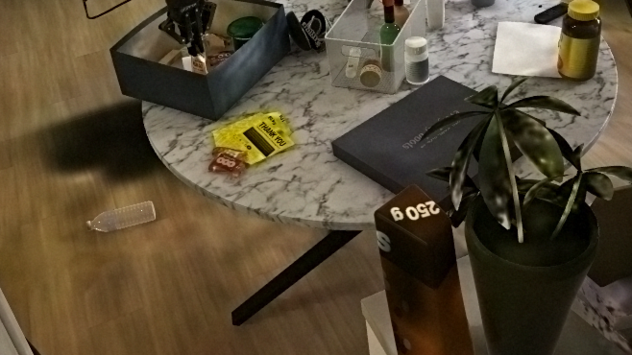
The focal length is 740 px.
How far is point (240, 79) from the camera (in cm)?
160.2
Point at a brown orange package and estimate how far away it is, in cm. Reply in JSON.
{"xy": [417, 272], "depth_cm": 105.5}
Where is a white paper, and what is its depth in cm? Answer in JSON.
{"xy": [519, 37], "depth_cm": 172.3}
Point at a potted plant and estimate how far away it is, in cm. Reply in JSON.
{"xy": [523, 238], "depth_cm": 105.2}
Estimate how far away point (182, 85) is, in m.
1.553
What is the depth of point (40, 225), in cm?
240.9
